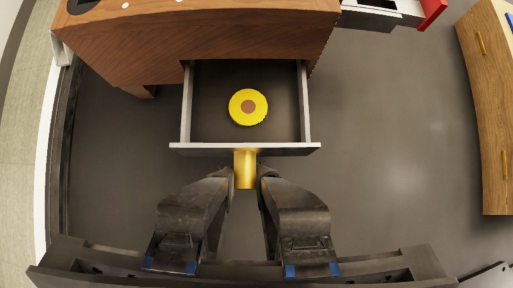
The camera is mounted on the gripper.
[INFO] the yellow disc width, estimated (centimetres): 2.6
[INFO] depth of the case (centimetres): 19.9
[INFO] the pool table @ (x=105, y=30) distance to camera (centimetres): 11.9
